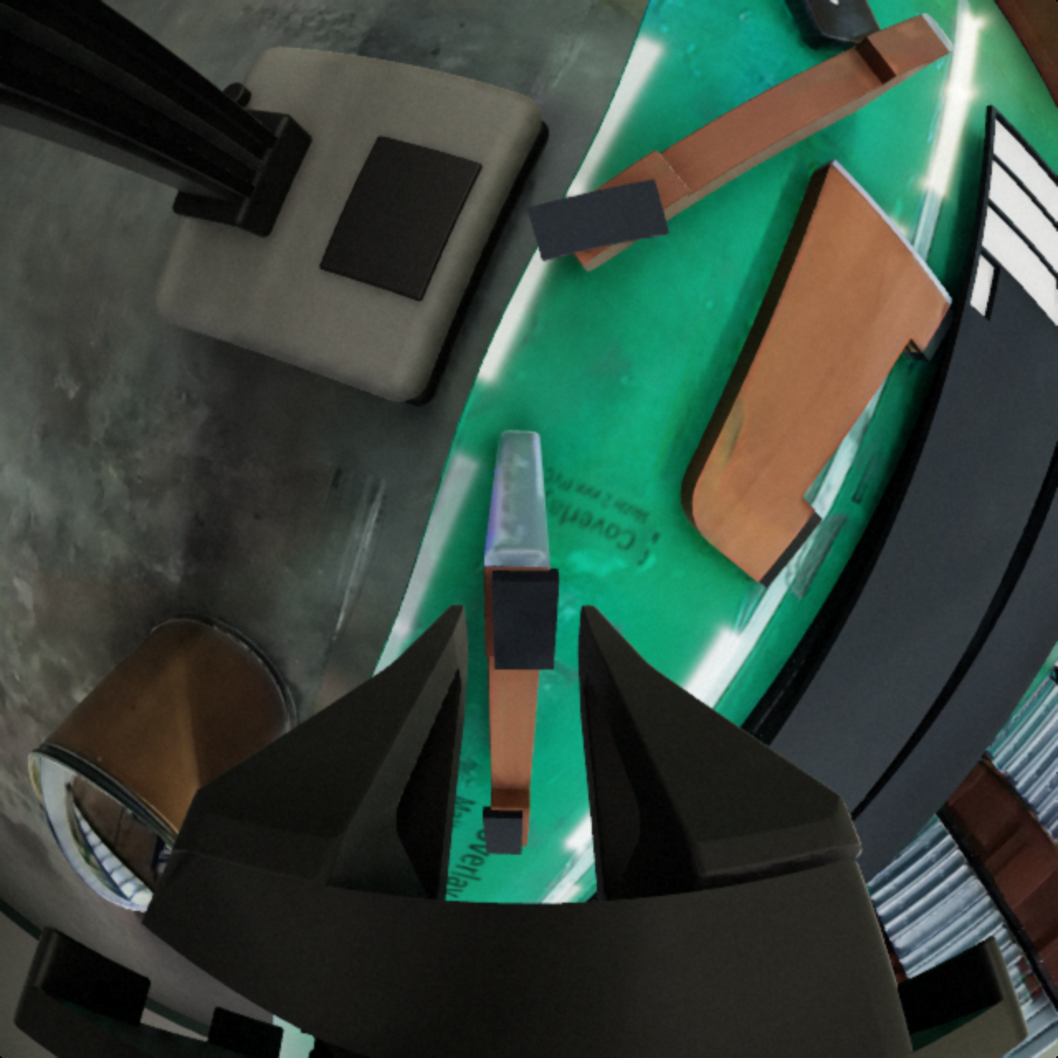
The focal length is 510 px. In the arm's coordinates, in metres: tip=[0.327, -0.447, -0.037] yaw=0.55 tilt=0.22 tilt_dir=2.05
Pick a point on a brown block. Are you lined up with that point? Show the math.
Brown block: pixel (822, 100)
Spot straight below the gripper: (522, 618)
Offset right in the picture ≈ 0.087 m
Offset up in the picture ≈ 0.148 m
Picture right, in the arm's axes = (cos(yaw), sin(yaw)) = (cos(0.55), sin(0.55)) = (0.853, 0.523)
Picture up, in the arm's axes = (-sin(yaw), cos(yaw)) = (-0.523, 0.853)
Move = offset right · picture right + offset up · picture up = 0.087 · (0.853, 0.523) + 0.148 · (-0.523, 0.853) = (-0.003, 0.172) m
Goal = tip + move = (0.327, -0.447) + (-0.003, 0.172) = (0.324, -0.275) m
Length of the move = √((-0.003)² + 0.172²) = 0.172 m
Lined up (within 0.02 m)? 0.172 ≥ 0.02, so no
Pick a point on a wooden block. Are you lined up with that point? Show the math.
Wooden block: pixel (776, 400)
Spot straight below the gripper: (522, 618)
Offset right in the picture ≈ 0.091 m
Offset up in the picture ≈ 0.050 m
Picture right, in the arm's axes = (cos(yaw), sin(yaw)) = (cos(0.55), sin(0.55)) = (0.853, 0.523)
Picture up, in the arm's axes = (-sin(yaw), cos(yaw)) = (-0.523, 0.853)
Move = offset right · picture right + offset up · picture up = 0.091 · (0.853, 0.523) + 0.050 · (-0.523, 0.853) = (0.051, 0.090) m
Goal = tip + move = (0.327, -0.447) + (0.051, 0.090) = (0.378, -0.357) m
Length of the move = √(0.051² + 0.090²) = 0.103 m
Lined up (within 0.02 m)? 0.103 ≥ 0.02, so no
